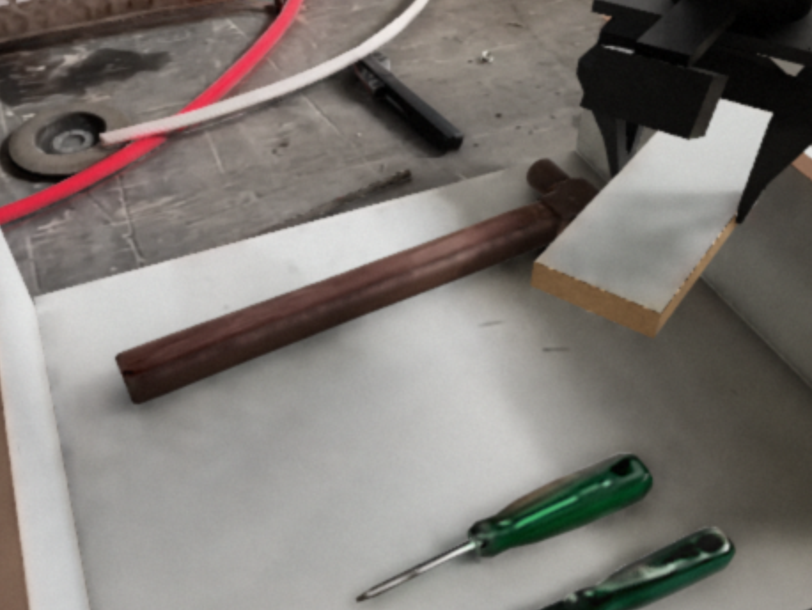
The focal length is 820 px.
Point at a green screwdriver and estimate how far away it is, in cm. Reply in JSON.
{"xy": [543, 504], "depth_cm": 45.1}
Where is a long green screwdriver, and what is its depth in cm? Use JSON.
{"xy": [713, 545], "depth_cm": 42.9}
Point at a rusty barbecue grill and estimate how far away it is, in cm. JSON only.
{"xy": [144, 0], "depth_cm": 88.7}
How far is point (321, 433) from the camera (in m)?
0.516
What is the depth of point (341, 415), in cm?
52.5
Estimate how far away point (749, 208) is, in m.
0.389
